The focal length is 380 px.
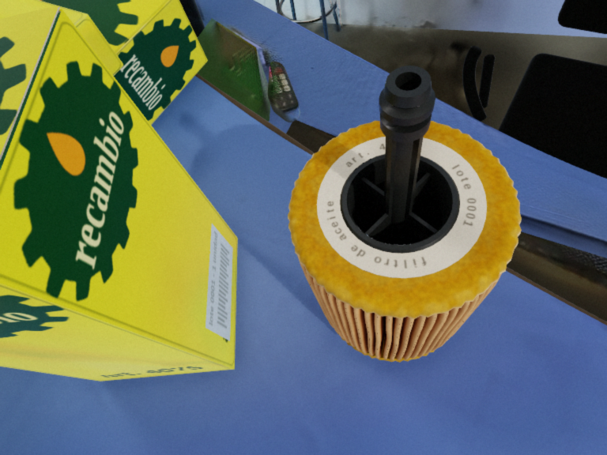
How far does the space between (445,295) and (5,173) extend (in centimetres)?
10.0

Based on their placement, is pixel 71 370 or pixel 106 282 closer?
pixel 106 282

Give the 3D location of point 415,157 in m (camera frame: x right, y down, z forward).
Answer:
(0.025, -0.016, 0.086)

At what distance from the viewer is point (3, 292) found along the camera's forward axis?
76mm

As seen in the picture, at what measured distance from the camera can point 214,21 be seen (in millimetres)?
806

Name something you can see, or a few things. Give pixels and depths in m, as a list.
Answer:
- orange oil filter (369, 209): 0.122 m

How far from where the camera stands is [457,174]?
109 millimetres

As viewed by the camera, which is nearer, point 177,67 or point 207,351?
point 207,351

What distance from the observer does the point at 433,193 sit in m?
0.119

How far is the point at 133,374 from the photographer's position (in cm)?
18.1

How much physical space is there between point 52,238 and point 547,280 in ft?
1.228

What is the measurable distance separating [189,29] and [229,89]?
1.812 ft

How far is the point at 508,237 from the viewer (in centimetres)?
9.9

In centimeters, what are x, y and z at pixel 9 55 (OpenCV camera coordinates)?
(-7.0, -4.1, 9.1)

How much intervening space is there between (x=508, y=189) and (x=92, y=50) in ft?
0.405

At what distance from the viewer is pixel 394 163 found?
0.293 ft

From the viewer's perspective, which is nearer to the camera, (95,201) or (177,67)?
(95,201)

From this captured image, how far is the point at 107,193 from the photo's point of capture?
10.7 cm
